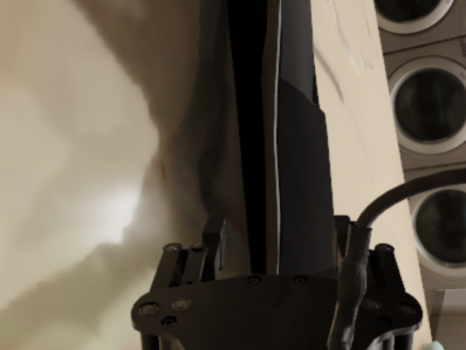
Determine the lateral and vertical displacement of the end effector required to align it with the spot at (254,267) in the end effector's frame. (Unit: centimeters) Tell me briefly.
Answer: Shift 1.6 cm left and 6.1 cm down.
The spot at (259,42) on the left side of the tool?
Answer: yep
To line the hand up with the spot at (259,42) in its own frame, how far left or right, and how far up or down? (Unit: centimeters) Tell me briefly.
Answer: Move the gripper 1.6 cm left and 6.7 cm up.
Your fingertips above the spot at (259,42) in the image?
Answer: Nope.
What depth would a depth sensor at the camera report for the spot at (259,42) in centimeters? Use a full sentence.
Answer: The distance from the camera to the spot at (259,42) comes out to 36.3 cm.
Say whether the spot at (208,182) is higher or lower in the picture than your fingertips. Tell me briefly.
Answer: In the picture, the spot at (208,182) appears higher than the fingertips.
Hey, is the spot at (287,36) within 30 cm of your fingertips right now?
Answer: yep
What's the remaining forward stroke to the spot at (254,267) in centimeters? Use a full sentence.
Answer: The axial distance from the jaws to the spot at (254,267) is 7.2 cm.
